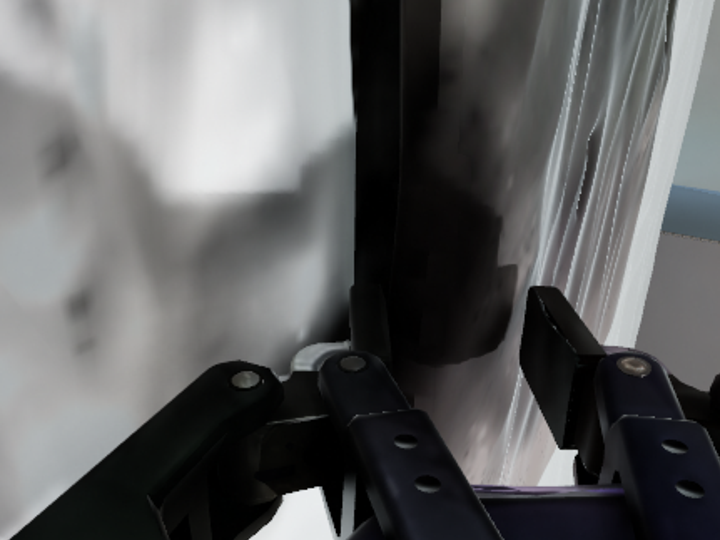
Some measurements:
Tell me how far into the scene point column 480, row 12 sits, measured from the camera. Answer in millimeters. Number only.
129
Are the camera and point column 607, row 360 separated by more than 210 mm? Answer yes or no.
no
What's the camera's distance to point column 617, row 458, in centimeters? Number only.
9.8
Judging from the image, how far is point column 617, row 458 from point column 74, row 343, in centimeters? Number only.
8.6
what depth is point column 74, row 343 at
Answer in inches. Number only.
4.4
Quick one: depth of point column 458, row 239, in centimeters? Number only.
14.5
